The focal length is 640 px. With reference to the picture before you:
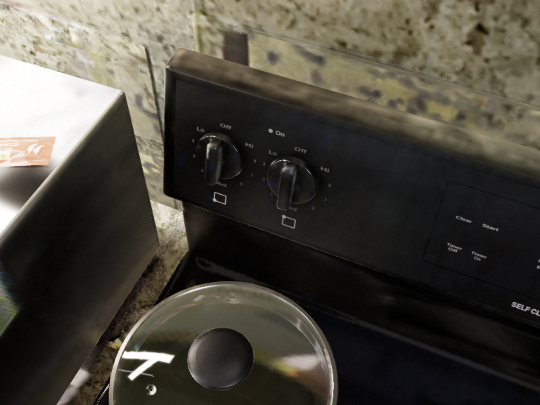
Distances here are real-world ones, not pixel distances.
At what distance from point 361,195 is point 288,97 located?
10.7 cm

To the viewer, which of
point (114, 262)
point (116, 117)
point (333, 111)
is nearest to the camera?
point (333, 111)

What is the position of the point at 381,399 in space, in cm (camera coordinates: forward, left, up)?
(67.1, -11.7, -20.8)

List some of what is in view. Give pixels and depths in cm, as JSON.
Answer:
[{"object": "sachet", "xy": [18, 152], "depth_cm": 57.0}, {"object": "stove knob", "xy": [285, 173], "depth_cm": 55.1}]

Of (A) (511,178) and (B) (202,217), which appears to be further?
(B) (202,217)

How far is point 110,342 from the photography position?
2.538ft

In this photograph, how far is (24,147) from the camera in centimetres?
57.3

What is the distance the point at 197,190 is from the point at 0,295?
0.203 m

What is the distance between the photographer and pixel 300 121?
0.544 metres

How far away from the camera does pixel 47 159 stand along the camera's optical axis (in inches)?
22.39

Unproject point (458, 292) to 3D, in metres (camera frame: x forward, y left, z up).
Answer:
(0.573, -0.170, -0.081)

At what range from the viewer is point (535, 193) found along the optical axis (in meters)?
0.496

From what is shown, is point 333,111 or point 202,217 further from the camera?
point 202,217

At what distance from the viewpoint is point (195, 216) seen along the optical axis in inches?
28.10

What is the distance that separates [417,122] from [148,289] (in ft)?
1.451

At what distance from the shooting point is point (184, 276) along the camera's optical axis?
760mm

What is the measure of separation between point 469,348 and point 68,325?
0.426 meters

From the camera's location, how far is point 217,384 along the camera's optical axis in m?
0.518
